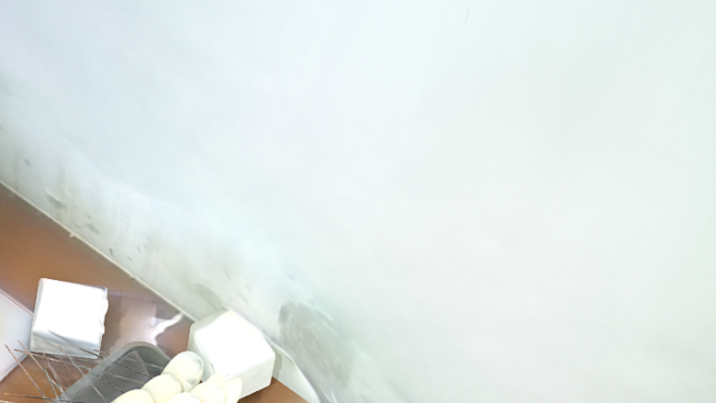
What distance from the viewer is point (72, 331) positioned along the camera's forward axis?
9.186ft

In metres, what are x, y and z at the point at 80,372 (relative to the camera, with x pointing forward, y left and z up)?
(2.776, 0.365, -0.225)

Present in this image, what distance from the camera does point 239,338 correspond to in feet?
9.21

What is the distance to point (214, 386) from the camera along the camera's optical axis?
9.036ft

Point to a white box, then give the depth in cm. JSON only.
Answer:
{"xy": [69, 321], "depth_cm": 280.8}

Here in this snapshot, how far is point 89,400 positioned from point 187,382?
0.438ft

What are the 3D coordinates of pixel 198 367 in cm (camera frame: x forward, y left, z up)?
(278.1, 21.0, -21.9)

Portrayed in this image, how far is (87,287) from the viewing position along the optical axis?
2.84 m

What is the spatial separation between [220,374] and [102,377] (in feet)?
0.52

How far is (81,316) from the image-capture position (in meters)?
2.82

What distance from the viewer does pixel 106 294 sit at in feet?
9.35

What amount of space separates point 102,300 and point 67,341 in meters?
0.07

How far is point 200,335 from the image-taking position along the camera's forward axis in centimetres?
280.0

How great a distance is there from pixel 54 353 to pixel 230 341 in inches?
9.56

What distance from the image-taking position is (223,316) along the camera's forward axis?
9.260 feet
